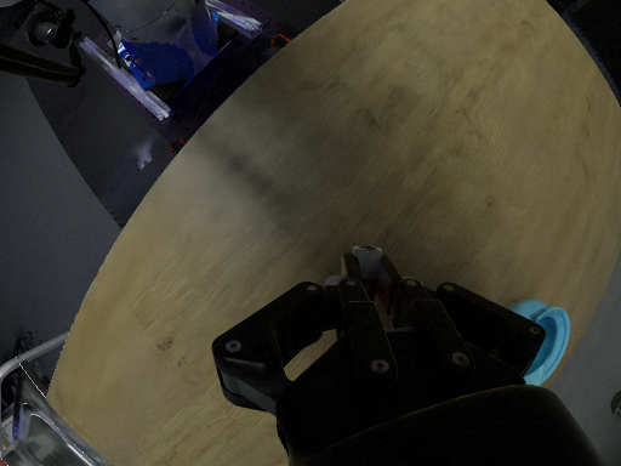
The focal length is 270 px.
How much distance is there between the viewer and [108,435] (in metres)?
0.262

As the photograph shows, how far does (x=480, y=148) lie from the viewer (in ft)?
0.875

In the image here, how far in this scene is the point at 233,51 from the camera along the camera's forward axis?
1.302 ft

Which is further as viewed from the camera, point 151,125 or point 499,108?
point 151,125

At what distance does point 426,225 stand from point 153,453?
491 millimetres

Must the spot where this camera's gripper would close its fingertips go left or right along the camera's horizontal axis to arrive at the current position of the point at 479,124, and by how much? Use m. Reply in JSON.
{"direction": "right", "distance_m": 0.168}

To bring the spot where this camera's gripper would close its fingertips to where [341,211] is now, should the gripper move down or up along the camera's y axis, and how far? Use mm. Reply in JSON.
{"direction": "up", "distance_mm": 43}

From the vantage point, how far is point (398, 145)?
0.263 m

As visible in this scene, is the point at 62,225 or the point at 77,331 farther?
the point at 62,225

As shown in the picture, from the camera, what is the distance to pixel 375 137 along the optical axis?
261mm

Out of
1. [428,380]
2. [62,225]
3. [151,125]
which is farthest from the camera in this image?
[62,225]

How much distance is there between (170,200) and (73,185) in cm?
149.9

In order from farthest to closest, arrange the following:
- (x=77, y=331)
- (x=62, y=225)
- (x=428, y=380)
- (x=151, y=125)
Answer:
(x=62, y=225)
(x=151, y=125)
(x=77, y=331)
(x=428, y=380)

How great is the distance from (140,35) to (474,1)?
0.487 m

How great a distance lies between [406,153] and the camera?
0.864 ft

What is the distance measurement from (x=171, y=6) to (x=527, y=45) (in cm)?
52.3

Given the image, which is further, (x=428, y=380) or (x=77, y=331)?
(x=77, y=331)

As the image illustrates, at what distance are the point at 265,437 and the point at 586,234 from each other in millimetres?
562

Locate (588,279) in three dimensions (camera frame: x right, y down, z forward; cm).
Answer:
(47.1, 7.9, 28.5)

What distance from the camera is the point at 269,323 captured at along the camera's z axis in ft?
0.305

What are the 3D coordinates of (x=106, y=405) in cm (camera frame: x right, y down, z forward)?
(-29.6, 25.0, 26.0)

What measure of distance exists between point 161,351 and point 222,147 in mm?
236

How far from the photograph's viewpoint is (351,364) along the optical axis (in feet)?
0.256

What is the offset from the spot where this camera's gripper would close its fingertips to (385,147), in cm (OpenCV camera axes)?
(4.2, -10.9, 9.2)

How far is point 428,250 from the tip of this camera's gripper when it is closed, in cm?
13.3

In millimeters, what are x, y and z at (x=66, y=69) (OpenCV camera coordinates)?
(-92, -62, 60)

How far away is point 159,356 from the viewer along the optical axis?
26.1 cm
